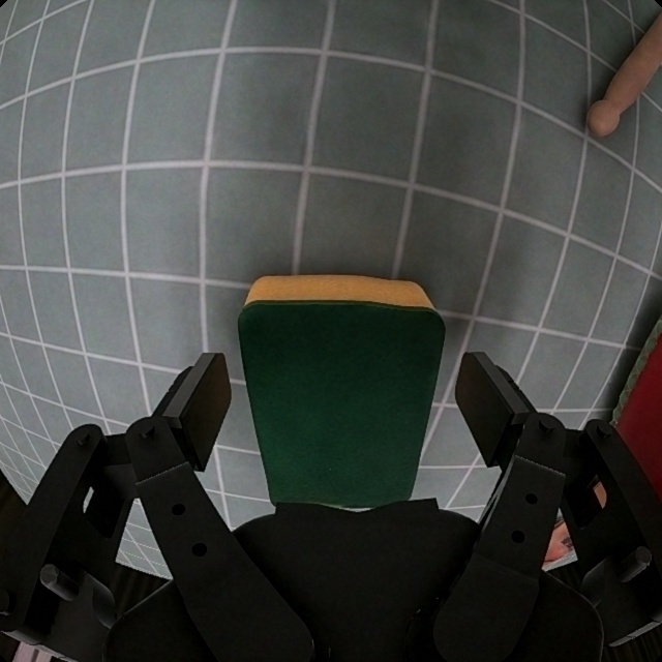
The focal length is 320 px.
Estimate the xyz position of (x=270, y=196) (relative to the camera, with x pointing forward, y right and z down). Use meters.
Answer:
(0.110, -0.022, -0.050)

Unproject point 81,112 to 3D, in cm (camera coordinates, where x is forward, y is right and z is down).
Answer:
(8.6, -11.1, -9.7)

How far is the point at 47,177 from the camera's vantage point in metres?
0.097

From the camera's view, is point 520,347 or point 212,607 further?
point 520,347

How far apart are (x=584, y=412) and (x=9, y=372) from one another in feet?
1.323

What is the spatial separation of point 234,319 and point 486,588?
12.6 centimetres

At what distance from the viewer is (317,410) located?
0.364 ft

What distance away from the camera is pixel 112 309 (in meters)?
0.130

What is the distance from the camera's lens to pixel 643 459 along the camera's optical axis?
105 millimetres

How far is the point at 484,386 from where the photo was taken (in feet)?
0.296

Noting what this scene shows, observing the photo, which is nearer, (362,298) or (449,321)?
(362,298)

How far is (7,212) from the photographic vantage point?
0.333 ft

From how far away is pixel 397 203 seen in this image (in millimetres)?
110

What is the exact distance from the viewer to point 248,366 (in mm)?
105

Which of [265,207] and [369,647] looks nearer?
[369,647]

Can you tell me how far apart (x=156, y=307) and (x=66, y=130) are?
0.100 metres

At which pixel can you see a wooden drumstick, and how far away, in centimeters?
[597, 114], 7.5 centimeters

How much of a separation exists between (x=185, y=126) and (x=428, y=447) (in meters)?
0.193
